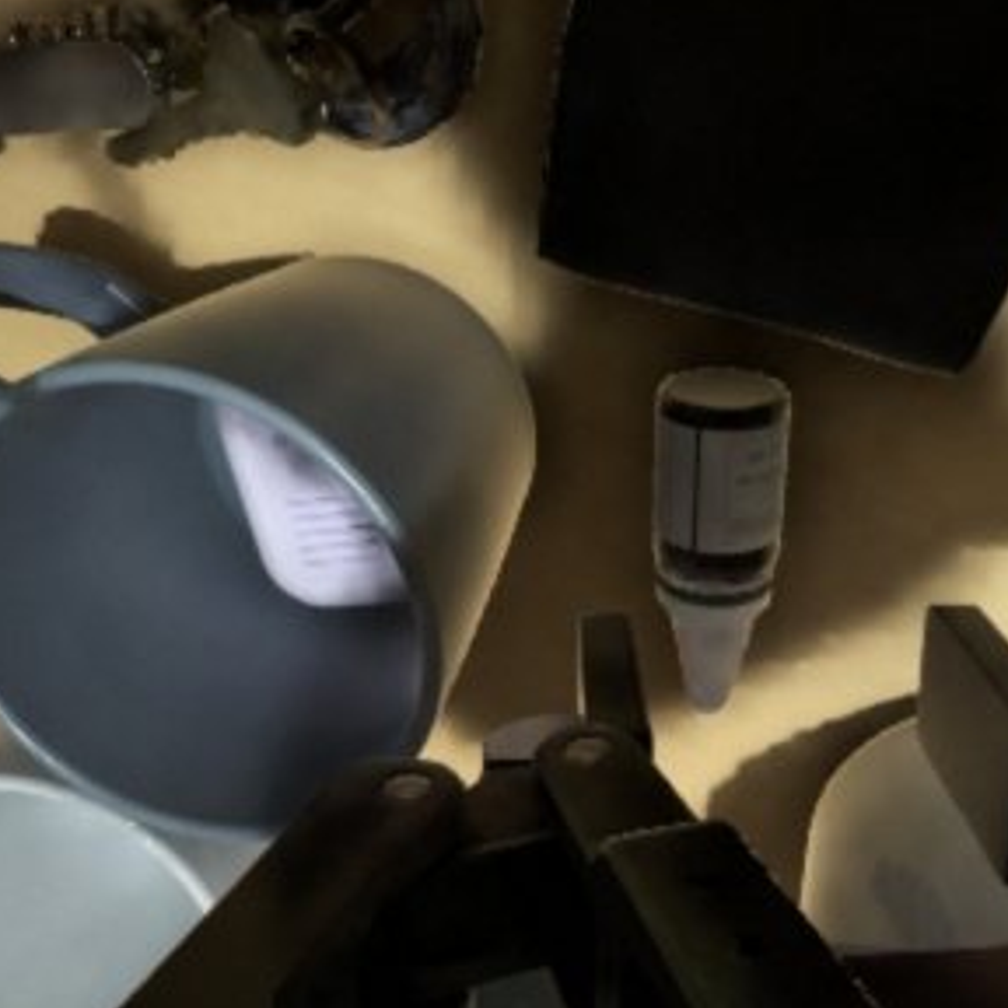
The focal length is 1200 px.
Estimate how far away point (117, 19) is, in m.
0.236
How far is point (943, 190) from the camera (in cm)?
19.7
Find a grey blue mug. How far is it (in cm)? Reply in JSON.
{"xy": [96, 526], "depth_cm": 23.3}
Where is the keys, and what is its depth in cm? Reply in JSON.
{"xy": [159, 19], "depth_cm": 23.4}
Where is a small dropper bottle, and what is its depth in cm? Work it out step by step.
Position in the image: (733, 512)
Edges: (722, 368), (722, 584)
Size in pixels = 584 - 368 = 216 px
Real size ≈ 4.4 cm
Distance = focal length * real size / size in pixels = 1200 * 4.4 / 216 = 24.4 cm
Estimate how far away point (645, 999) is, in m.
0.100
